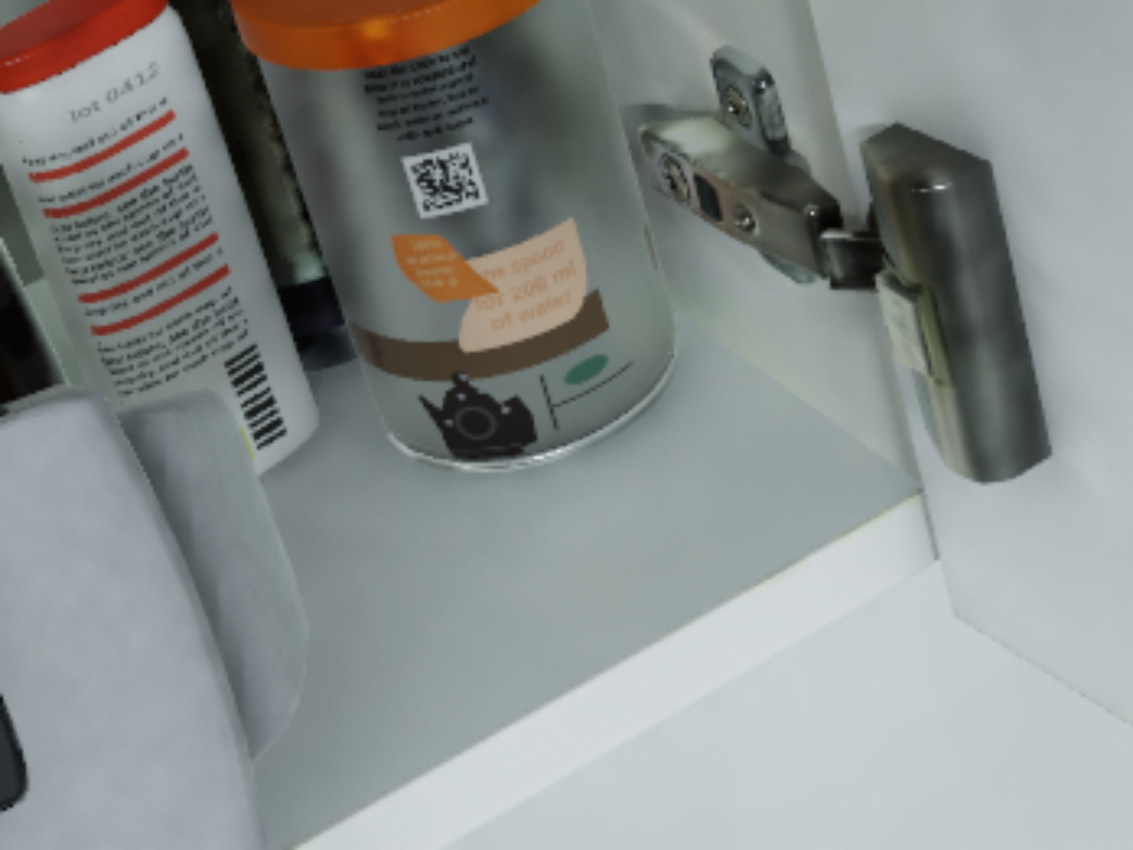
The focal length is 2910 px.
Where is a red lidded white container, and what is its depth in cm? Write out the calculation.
Pixel: (135, 203)
Endpoints: (42, 273), (245, 202)
Apparent size = sqrt((245 - 42)**2 + (273 - 202)**2) = 215 px
True size ~ 4.8 cm
Depth = focal length * true size / apparent size = 2910 * 4.8 / 215 = 65.0 cm
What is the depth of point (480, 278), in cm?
62.1
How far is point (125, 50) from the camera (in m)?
0.622
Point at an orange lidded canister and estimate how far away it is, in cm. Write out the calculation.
Pixel: (480, 174)
Endpoints: (332, 283), (641, 188)
Apparent size = sqrt((641 - 332)**2 + (283 - 188)**2) = 323 px
True size ~ 7.1 cm
Depth = focal length * true size / apparent size = 2910 * 7.1 / 323 = 64.0 cm
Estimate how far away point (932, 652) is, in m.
0.986
